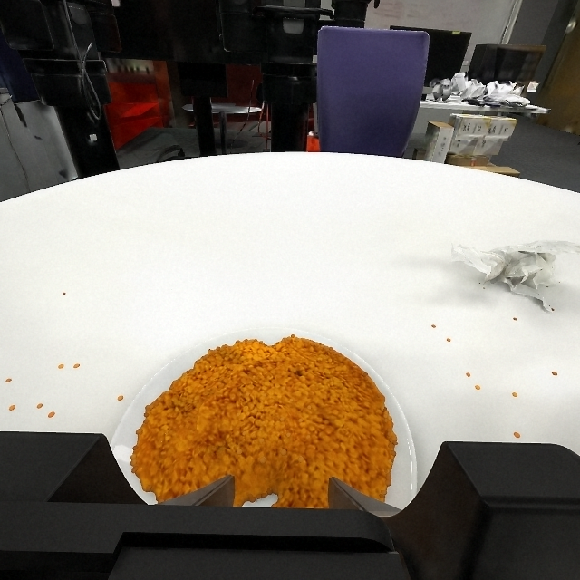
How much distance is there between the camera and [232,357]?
25.7 cm

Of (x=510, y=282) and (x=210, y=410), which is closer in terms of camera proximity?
(x=210, y=410)

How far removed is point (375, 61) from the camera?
50.78 inches

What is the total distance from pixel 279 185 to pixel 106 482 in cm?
63.3

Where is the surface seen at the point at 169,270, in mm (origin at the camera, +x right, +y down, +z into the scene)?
(-144, -23, 381)

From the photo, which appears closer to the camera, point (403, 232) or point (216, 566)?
point (216, 566)

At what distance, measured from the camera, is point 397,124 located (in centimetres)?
141.7

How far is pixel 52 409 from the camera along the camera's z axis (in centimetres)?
23.2

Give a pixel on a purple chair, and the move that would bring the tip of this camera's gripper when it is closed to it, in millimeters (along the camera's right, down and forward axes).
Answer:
[357,90], offset (285, -920, 1183)

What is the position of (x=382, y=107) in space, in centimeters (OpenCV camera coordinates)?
(40.2, -78.9, 137.5)

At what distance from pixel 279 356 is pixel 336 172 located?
563 millimetres

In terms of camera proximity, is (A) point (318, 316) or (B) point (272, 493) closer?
(B) point (272, 493)

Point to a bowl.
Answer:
(406, 467)

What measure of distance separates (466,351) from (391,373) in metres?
0.080

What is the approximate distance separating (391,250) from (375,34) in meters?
1.272

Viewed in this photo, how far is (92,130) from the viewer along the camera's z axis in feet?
5.001

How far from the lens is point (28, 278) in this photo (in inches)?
14.19

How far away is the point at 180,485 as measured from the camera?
7.18 inches

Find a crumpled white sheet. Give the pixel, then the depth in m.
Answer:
(502, 264), 0.370 m

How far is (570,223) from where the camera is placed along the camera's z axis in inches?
20.42
